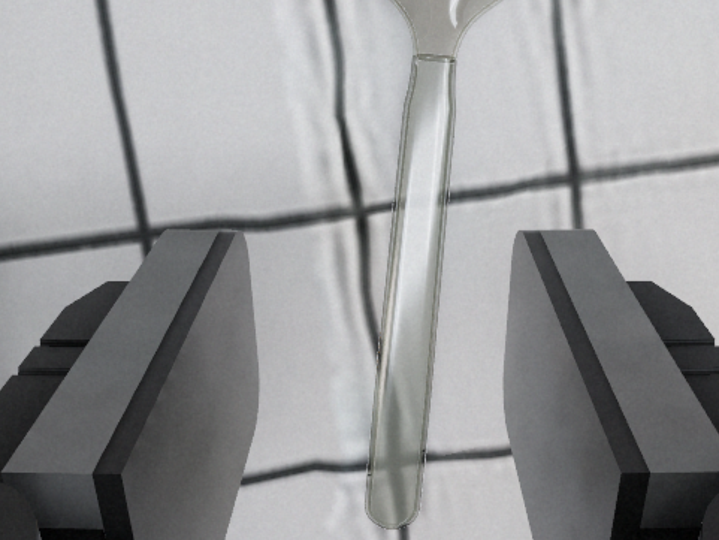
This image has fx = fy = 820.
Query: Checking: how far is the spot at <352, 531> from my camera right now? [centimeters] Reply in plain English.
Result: Looking through the camera, the spot at <352, 531> is about 15.2 centimeters away.
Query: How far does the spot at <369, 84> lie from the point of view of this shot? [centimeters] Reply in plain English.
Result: Looking through the camera, the spot at <369, 84> is about 14.2 centimeters away.
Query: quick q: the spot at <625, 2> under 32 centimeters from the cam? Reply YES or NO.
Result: YES.
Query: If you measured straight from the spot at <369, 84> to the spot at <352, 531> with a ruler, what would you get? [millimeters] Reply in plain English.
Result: The distance separating the spot at <369, 84> and the spot at <352, 531> is roughly 81 millimeters.
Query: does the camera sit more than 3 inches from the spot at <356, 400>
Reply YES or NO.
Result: YES.
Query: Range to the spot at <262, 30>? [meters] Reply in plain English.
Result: Along the camera's viewing axis, the spot at <262, 30> is 0.142 meters out.
